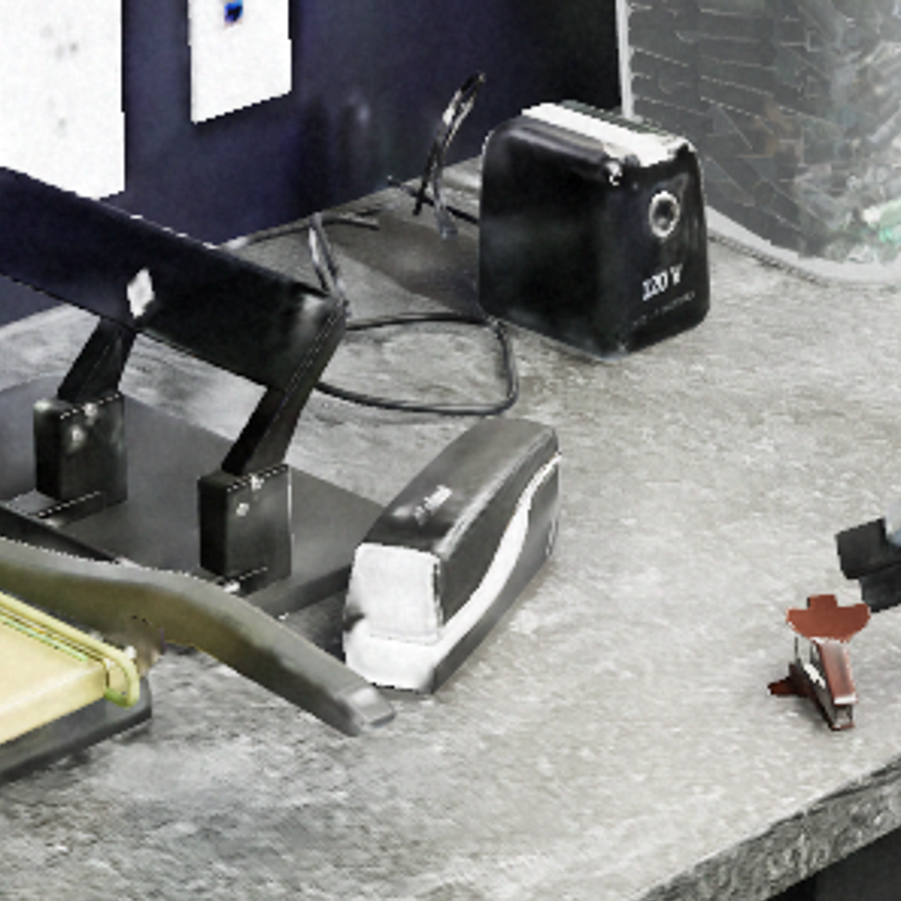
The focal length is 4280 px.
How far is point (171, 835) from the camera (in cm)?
173.0
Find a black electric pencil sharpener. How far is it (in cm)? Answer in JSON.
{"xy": [571, 216], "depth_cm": 214.0}
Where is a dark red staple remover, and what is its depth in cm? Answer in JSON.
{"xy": [832, 678], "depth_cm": 180.4}
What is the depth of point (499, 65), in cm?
241.6
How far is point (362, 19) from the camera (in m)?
2.324
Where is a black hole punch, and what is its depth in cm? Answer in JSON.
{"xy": [62, 444], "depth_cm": 193.7}
